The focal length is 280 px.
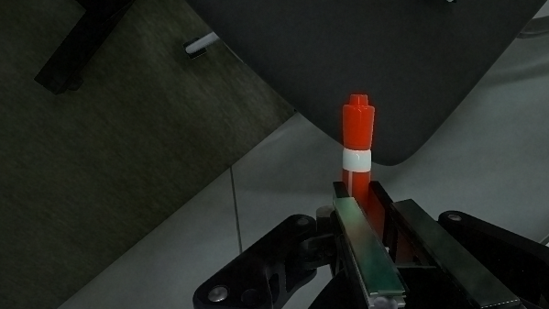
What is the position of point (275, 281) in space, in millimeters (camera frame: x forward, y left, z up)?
(104, -1, -47)

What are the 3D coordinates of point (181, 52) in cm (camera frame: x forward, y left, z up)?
(97.0, 30.2, 33.8)

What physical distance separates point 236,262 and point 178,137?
1008 millimetres

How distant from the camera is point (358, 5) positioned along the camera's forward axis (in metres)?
0.29

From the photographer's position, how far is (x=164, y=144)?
3.419 ft

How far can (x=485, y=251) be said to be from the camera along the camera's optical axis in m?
0.11

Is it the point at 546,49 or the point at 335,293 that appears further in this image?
the point at 546,49

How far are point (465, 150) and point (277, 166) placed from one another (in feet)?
1.63

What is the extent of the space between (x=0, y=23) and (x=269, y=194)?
0.91 metres

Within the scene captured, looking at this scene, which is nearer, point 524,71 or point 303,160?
point 524,71

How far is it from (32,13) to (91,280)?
3.029 ft

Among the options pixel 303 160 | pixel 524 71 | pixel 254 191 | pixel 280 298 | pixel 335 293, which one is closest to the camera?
pixel 335 293

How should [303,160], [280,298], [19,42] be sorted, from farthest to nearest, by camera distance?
1. [19,42]
2. [303,160]
3. [280,298]

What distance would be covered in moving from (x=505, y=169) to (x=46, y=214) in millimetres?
1298

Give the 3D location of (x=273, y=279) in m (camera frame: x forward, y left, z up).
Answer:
(0.104, 0.000, -0.046)

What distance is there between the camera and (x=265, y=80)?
0.34m

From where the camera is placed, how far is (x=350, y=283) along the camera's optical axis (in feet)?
0.26

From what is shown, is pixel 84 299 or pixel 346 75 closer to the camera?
pixel 346 75

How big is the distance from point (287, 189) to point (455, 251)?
0.58 metres

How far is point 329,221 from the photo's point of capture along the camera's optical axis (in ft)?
0.41

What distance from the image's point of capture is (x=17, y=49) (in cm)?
89.7

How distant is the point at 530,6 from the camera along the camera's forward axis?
31.9 cm

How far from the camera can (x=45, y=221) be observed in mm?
1045
